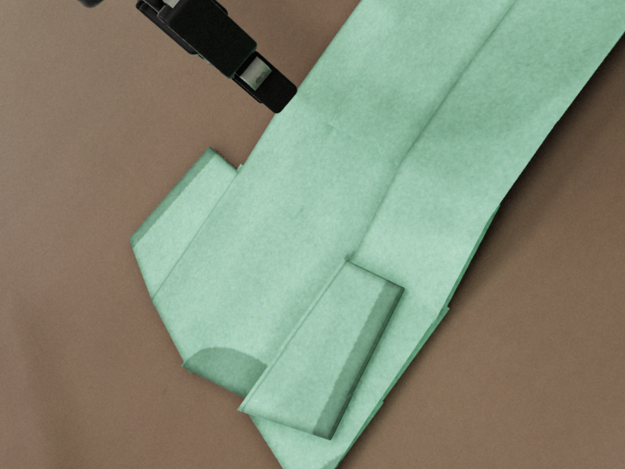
Could you estimate how far pixel (72,254) is from the camera, in mm?
898
Checking: how far is pixel (43,159) from my camera right now, in mm?
1004
what depth is pixel (347,307) at
In mm, please.
652
How much further away from here is pixel (212,331) than pixel (478,279), in mm?
118
Quick one: depth of pixel (356,461), in mm?
611
What's the camera depth reading for pixel (598,58), in mm?
604
